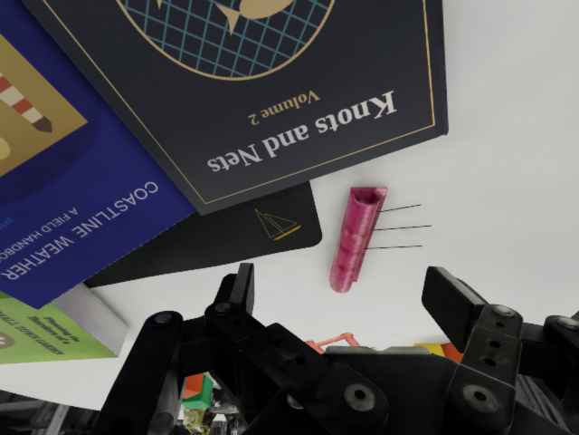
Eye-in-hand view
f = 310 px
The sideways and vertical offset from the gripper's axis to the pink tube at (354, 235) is 4.7 centimeters right and 3.6 centimeters down.
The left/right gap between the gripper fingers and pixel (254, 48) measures 4.3 centimeters left.
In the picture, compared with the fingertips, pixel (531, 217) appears higher.
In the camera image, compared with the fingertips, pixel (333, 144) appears higher.
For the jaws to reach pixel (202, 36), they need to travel 7.3 centimeters left, 12.2 centimeters up and 4.8 centimeters forward.
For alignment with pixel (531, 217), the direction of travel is right.
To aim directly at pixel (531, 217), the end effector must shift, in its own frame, down.
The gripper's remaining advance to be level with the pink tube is 15.3 centimeters.
